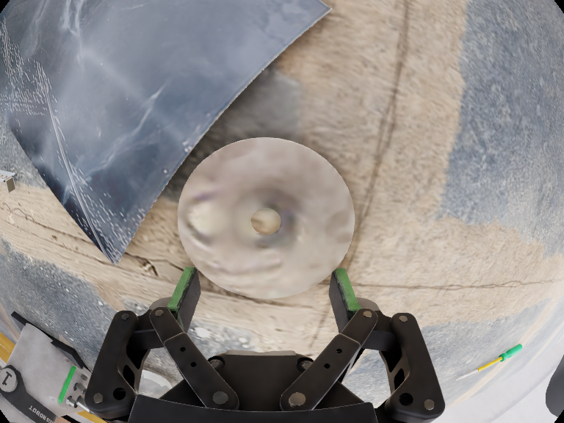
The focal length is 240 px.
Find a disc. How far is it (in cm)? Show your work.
Location: (264, 265)
Endpoints: (177, 211), (353, 224)
Size in pixels = √((353 − 177)² + (224 − 211)²) = 176 px
Physical size ≈ 9.8 cm
Distance from the camera = focal length × physical size / size in pixels = 240 × 9.8 / 176 = 13.4 cm
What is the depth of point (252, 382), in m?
0.074
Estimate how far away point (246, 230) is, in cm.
14.1
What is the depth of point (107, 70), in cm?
9.3
